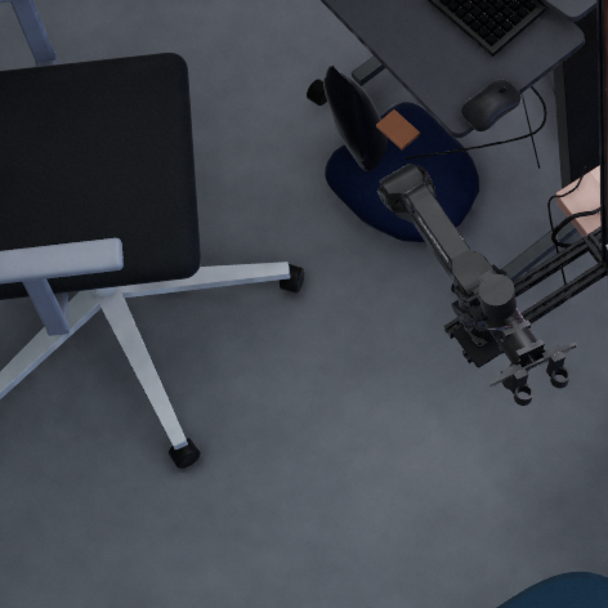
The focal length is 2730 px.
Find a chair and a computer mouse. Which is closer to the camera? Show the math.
Chair: pixel (108, 156), depth ~ 515.0 cm
Computer mouse: pixel (479, 114), depth ~ 466.2 cm
Compare the depths: 466.2 < 515.0
Closer to the camera: computer mouse
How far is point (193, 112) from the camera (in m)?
5.756
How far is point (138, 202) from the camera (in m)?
5.111
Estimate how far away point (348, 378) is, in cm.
551.3
